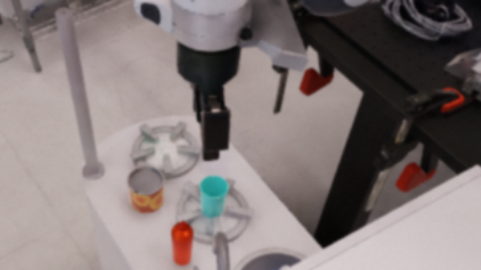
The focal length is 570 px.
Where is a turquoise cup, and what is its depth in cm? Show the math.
Position in the image: (215, 193)
Opposite edges: (213, 175), (213, 216)
Span in the image = 216 - 175 = 41 px
Physical span ≈ 7.1 cm
Depth = focal length × physical span / span in the image = 570 × 7.1 / 41 = 98.7 cm
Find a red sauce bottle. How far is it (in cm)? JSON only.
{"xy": [185, 249], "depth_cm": 92.5}
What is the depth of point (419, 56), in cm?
88.6
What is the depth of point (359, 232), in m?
0.548
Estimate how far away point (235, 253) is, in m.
0.982
